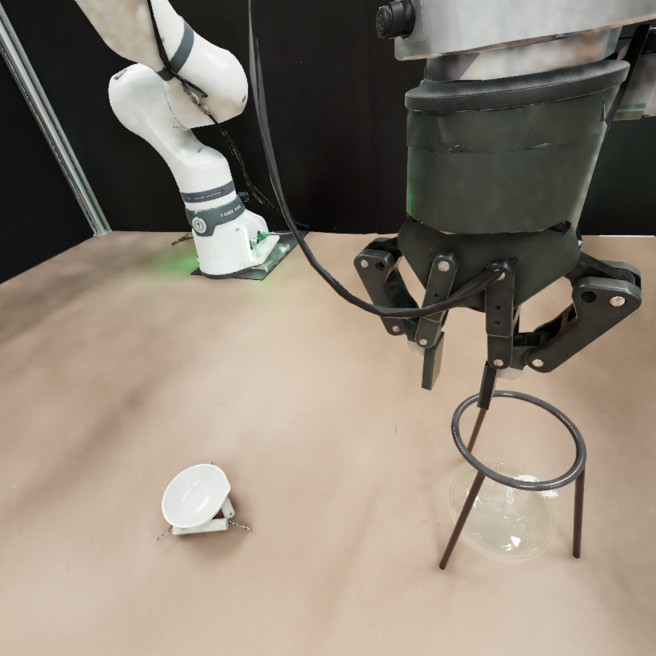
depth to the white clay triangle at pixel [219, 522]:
34.4 cm
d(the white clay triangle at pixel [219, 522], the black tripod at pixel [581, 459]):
30.7 cm
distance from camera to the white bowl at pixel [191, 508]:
35.8 cm
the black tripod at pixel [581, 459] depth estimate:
23.9 cm
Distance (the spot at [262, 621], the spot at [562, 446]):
33.5 cm
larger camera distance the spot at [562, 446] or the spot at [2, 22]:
the spot at [2, 22]
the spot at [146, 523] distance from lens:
36.1 cm
